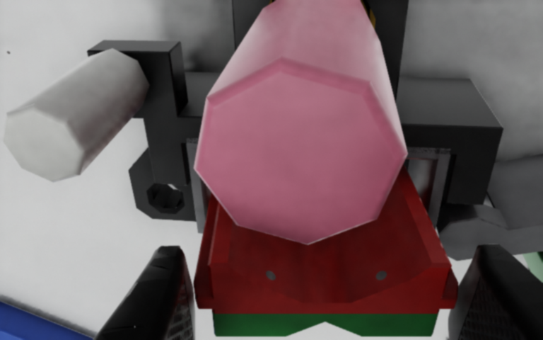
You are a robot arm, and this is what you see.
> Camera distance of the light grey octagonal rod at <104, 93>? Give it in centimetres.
It's 8.0 cm away.
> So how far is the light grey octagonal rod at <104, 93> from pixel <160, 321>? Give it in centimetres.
About 4.0 cm.
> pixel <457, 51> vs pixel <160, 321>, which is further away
Pixel <457, 51> is farther.
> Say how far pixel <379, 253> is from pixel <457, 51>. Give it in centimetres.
Around 5.7 cm.
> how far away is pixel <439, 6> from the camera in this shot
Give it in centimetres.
10.8 cm, roughly.
